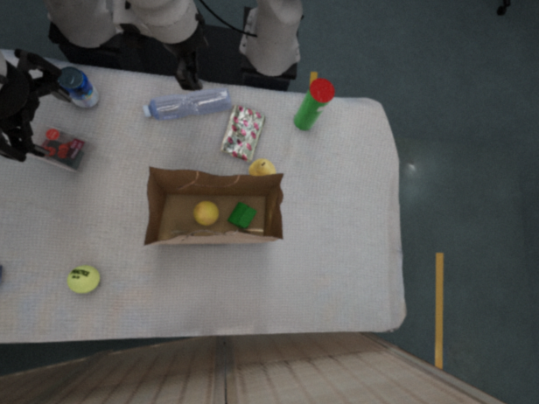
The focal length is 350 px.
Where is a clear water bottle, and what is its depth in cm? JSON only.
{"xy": [184, 102], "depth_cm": 94.6}
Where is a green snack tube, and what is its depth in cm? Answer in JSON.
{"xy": [307, 112], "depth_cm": 96.1}
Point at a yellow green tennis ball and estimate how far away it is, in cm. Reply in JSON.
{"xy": [80, 275], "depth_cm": 81.8}
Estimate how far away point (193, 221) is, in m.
0.958
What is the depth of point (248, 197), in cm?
100.6
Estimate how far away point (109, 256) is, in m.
0.897
